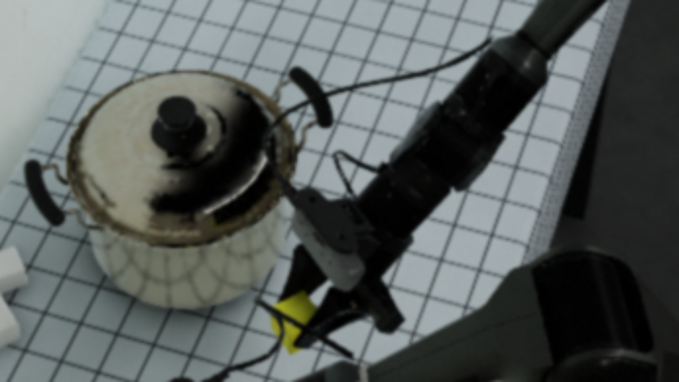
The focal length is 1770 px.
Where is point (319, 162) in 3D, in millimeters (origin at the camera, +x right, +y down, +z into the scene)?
(-20, -30, 1841)

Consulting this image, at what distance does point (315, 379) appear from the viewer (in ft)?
3.859

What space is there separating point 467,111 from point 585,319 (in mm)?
380

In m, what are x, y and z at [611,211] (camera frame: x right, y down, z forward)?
(0.420, 0.032, 2.752)

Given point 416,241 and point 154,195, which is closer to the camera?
point 154,195

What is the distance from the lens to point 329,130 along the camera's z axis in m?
1.868

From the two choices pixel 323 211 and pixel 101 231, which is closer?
pixel 323 211

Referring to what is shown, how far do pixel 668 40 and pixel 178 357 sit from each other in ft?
5.003

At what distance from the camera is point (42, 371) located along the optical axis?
1680 millimetres

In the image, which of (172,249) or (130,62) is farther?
(130,62)

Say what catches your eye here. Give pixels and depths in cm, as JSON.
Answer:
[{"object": "silver pot lid", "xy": [164, 170], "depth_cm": 163.3}, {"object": "white cube", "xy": [10, 268], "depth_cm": 172.2}]

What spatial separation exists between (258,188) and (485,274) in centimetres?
25.8

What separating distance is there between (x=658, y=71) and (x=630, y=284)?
179.2 cm

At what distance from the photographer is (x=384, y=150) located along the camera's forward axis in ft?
6.072

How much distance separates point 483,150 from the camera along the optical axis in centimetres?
148.2

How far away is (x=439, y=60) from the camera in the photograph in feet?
6.335

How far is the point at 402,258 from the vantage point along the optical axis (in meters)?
1.763

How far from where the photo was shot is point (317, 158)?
1.844 metres
